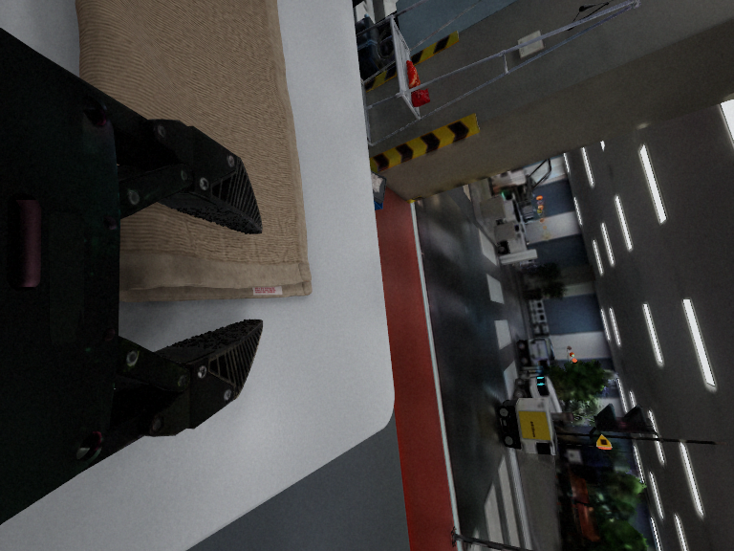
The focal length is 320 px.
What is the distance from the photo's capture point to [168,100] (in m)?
0.19

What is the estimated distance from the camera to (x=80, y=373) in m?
0.06

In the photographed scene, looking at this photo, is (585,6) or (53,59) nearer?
(53,59)

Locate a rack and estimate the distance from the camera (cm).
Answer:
[404,91], 181.2 cm

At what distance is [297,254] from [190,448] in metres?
0.15

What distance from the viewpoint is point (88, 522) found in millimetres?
142

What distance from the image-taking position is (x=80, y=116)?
63mm

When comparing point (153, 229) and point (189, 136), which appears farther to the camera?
point (153, 229)

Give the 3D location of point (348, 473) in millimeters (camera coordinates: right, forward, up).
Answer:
(-89, 1518, -946)

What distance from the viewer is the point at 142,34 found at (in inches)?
7.29

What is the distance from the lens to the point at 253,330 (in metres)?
0.17

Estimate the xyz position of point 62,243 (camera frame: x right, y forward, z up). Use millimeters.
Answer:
(-57, 60, 6)

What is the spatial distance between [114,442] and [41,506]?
8.9 centimetres

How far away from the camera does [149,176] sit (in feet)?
0.32

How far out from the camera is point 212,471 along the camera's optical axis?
192 millimetres

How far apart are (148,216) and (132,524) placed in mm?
151

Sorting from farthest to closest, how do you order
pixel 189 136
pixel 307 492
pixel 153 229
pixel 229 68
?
pixel 307 492
pixel 229 68
pixel 153 229
pixel 189 136

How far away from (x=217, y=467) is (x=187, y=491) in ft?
0.06
